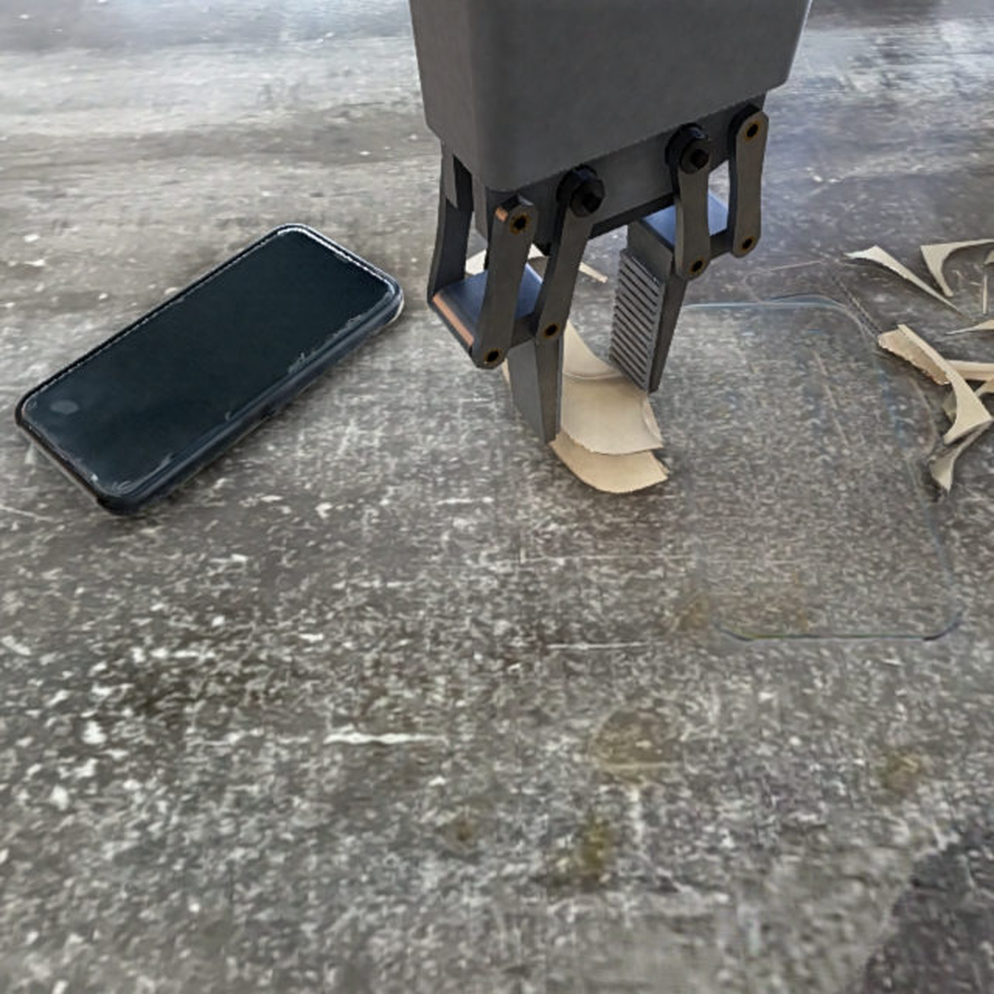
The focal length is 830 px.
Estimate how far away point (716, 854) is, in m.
0.24
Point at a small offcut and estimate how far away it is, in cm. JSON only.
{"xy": [884, 257], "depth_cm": 37.5}
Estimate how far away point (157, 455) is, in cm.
31.6
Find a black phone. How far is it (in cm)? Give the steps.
Location: (295, 320)
Edges: (62, 470), (347, 251)
Apparent size = sqrt((347 - 62)^2 + (470 - 251)^2) = 359 px
Physical size: about 15.4 cm
Depth = focal length * physical size / apparent size = 830 * 15.4 / 359 = 35.6 cm
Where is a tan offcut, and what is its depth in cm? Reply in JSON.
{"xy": [971, 404], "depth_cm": 31.0}
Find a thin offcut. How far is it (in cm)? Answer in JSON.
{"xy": [935, 261], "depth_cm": 37.4}
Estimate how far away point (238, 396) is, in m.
0.33
